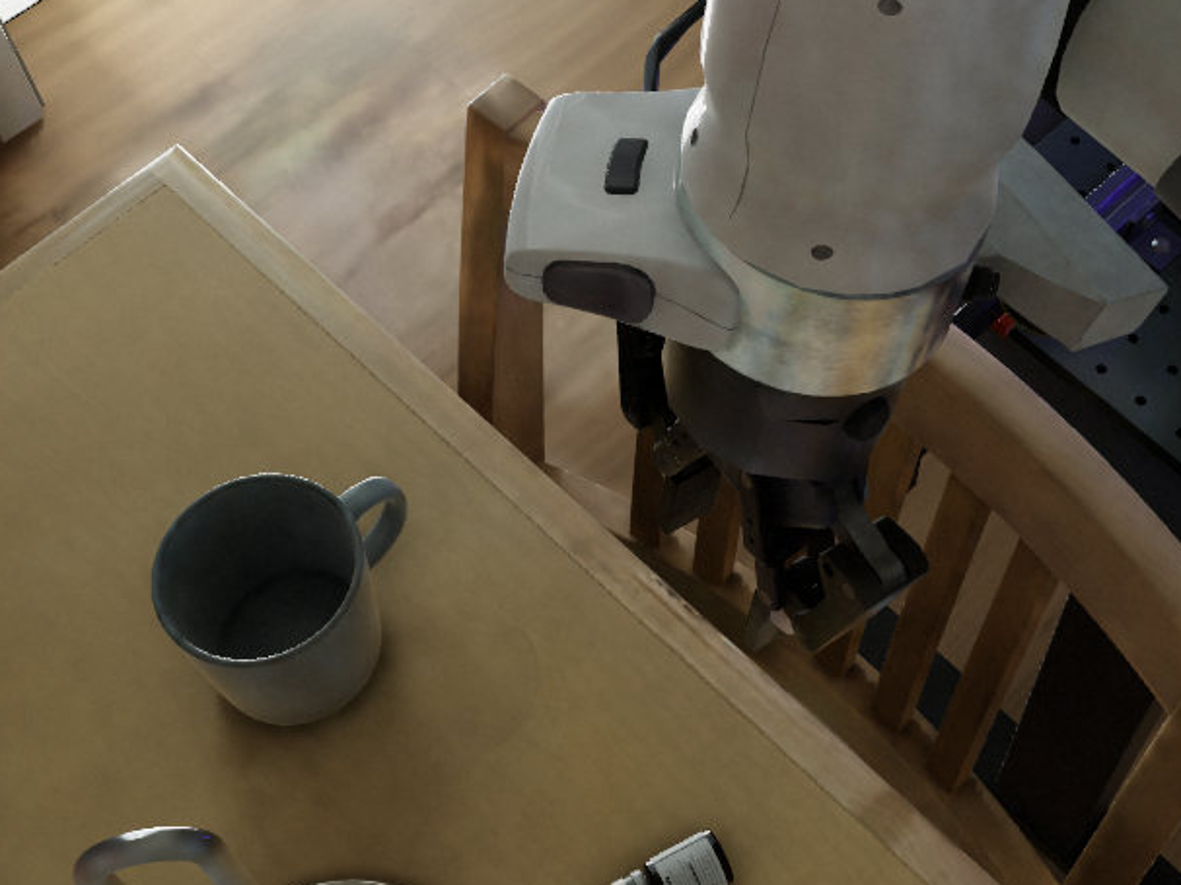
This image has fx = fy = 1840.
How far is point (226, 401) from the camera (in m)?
0.921
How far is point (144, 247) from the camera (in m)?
0.970
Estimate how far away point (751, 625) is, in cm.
64.7
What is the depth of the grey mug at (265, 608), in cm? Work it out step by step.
Physical size ~ 10.9 cm
Endpoints: (244, 713), (293, 474)
Size in pixels = sqrt((293 - 244)**2 + (713 - 474)**2) = 244 px
Distance from the camera = focal length * physical size / size in pixels = 1840 * 10.9 / 244 = 82.2 cm
